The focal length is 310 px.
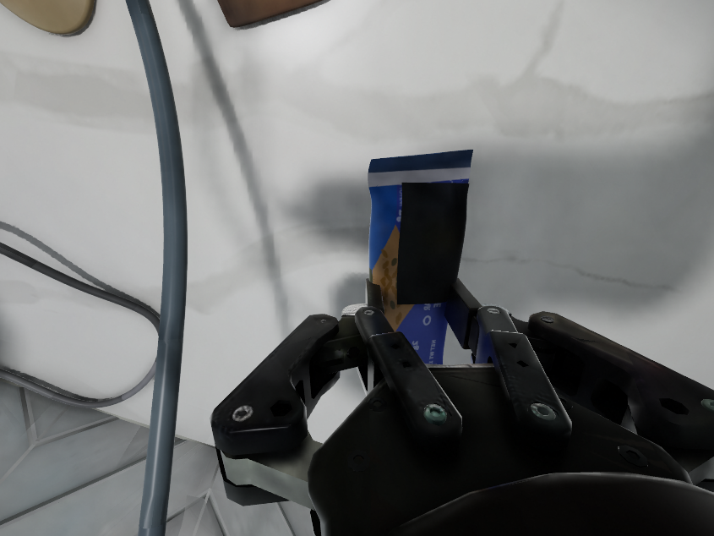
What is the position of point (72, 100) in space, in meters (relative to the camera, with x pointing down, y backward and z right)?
(-0.095, -0.170, -0.160)

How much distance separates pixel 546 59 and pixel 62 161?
29.0 cm

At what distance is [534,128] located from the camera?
0.185m

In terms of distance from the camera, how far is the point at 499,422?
0.078m

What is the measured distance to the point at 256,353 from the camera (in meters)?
0.266

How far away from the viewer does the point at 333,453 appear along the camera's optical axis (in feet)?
0.229

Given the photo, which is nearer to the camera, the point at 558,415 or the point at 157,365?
the point at 558,415

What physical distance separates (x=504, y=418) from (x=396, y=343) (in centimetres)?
3.4

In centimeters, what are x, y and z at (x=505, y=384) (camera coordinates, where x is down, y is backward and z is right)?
(3.1, -8.2, 3.9)

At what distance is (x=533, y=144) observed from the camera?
0.622 feet

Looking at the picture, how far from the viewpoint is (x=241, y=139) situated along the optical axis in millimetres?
182

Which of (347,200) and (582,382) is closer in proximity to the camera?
(582,382)

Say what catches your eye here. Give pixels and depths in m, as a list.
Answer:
- cord (158, 465): 0.104 m

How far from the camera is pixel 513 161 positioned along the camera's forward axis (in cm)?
19.4

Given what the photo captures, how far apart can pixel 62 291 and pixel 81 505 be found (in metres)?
0.170

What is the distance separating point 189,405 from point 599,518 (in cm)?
33.8

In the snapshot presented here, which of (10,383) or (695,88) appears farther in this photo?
(10,383)

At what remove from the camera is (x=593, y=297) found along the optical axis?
0.813ft
